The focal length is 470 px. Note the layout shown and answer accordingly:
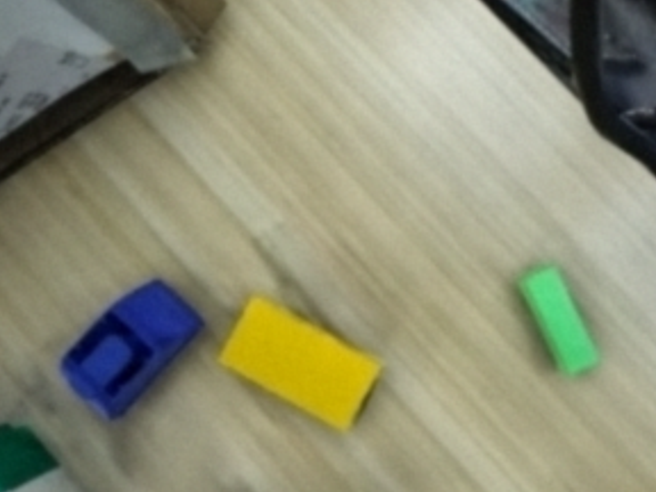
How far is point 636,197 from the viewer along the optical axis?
0.207 meters

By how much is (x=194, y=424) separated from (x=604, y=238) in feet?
0.724

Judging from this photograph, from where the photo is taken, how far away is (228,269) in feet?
0.816

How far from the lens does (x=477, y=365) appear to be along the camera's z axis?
0.714ft

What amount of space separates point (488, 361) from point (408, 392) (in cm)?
4.2

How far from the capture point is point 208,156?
0.256 m

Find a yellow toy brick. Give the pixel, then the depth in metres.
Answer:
(297, 345), 0.208 metres

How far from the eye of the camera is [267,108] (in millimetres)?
251

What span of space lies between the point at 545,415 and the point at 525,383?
0.059ft

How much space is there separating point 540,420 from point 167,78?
0.830 ft

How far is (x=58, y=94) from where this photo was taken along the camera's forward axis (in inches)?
9.64

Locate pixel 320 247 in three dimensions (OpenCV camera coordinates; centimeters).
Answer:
(-0.2, 0.1, 23.9)

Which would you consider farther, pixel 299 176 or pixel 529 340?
pixel 299 176

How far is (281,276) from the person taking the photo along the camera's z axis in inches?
9.55

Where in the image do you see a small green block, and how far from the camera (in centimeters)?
(556, 333), 19.5 centimeters

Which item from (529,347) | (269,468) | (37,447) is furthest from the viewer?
(37,447)

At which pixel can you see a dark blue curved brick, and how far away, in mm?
(133, 322), 228 mm

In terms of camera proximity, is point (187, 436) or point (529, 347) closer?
point (529, 347)

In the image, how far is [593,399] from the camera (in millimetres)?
204

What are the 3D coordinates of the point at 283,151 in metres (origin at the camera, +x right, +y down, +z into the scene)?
(-0.020, -0.047, 0.248)
